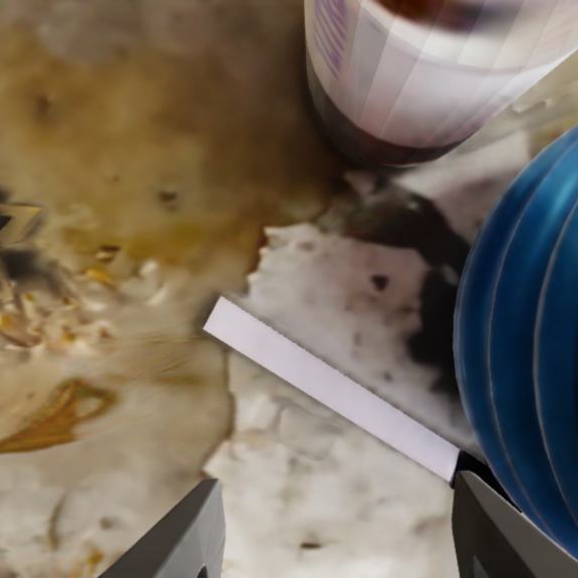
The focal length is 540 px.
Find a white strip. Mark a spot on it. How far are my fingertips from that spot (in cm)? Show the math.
Where the fingertips would meet: pixel (339, 500), depth: about 10.5 cm
White strip: pixel (419, 439), depth: about 27.2 cm
Ahead = object depth - fingertip depth = 27.2 - 10.5 = 16.7 cm
Right of the fingertips: about 3.6 cm
Down from the fingertips: about 3.4 cm
Total distance = sqrt(ahead^2 + right^2 + down^2) = sqrt(16.7^2 + 3.6^2 + 3.4^2) = 17.4 cm
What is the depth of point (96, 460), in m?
0.26
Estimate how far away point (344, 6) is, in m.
0.14
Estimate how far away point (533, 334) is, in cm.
17.3
